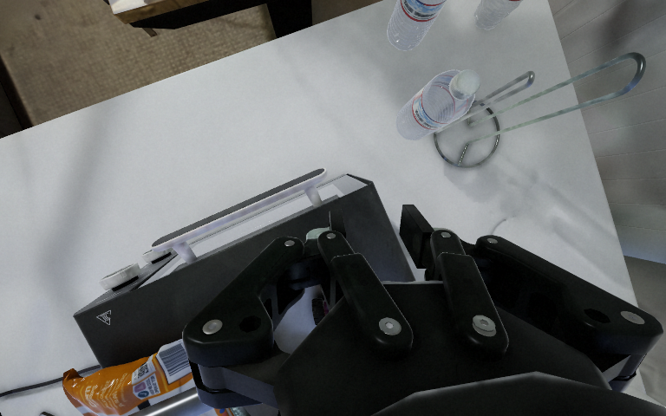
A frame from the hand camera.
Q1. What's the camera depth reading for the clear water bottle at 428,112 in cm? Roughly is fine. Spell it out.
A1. Thirty-six centimetres.

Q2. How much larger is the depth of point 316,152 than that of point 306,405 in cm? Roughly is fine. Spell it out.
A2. Forty-four centimetres.

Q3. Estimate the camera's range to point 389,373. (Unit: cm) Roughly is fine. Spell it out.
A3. Seven centimetres.

